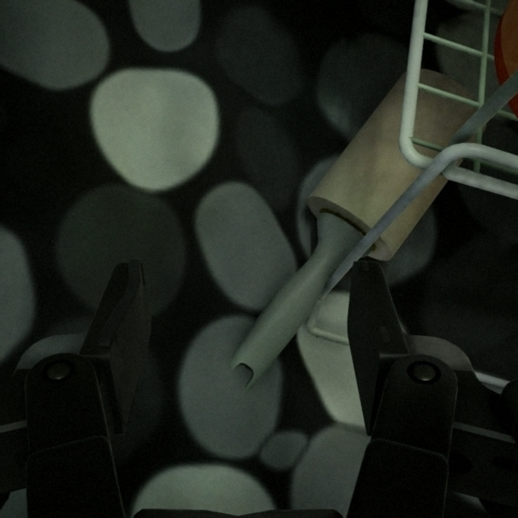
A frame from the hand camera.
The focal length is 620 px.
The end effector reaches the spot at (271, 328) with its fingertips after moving 0.010 m right, 0.127 m down and 0.151 m forward.
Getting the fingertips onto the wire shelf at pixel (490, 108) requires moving 0.083 m right, 0.022 m up and 0.078 m forward.
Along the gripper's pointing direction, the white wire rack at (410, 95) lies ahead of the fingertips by 0.121 m.
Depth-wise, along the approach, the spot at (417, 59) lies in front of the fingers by 0.136 m.
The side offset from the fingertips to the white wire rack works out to 0.065 m right.
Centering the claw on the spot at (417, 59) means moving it 0.070 m right and 0.026 m up.
